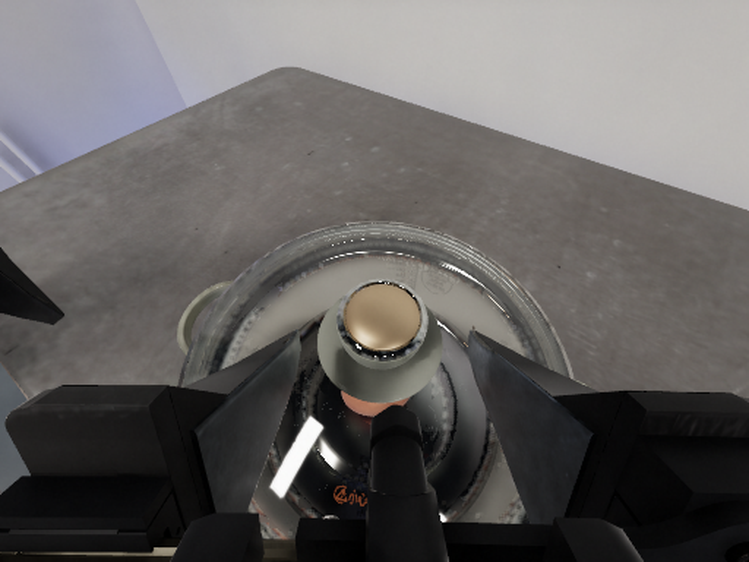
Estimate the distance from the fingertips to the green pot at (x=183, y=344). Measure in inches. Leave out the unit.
6.2
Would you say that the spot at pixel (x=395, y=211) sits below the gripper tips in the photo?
no
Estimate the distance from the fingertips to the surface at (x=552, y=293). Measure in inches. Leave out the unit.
13.0
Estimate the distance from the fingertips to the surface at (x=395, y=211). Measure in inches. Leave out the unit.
14.2
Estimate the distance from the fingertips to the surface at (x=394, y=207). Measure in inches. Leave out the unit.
14.5
